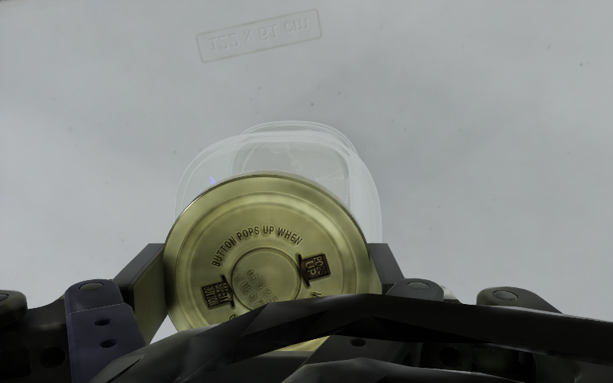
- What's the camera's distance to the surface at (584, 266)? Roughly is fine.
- about 34cm
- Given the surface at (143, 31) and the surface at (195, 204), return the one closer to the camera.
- the surface at (195, 204)
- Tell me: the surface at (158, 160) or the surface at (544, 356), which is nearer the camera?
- the surface at (544, 356)
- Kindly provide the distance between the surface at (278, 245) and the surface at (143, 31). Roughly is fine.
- about 22cm
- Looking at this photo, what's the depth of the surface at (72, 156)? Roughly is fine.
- about 33cm
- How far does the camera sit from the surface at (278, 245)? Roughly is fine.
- about 15cm
